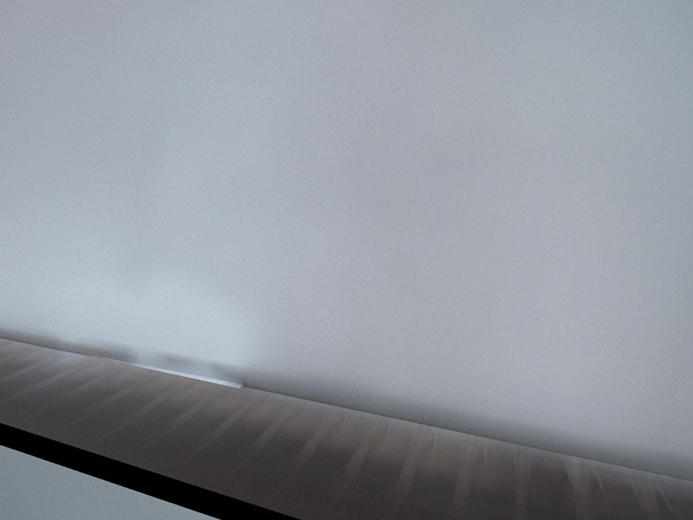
From the viewpoint, the spot at pixel [7, 418] is farther than the spot at pixel [327, 489] by approximately 0.051 meters.
The distance from the spot at pixel [57, 447] to the spot at pixel [7, 418] is 0.054 meters.
The camera sees the spot at pixel [162, 400] at a depth of 0.419 meters.
The distance between the camera and the spot at pixel [301, 409] comes out to 0.422 meters.
The spot at pixel [57, 447] has a depth from the camera of 0.358 meters.
The distance between the camera and the spot at pixel [254, 445] comes out to 0.368 meters.
The distance from the camera to the spot at pixel [363, 451] is 0.372 meters.
A straight line from the spot at pixel [327, 489] to the spot at pixel [301, 409] would be 0.100 meters long.
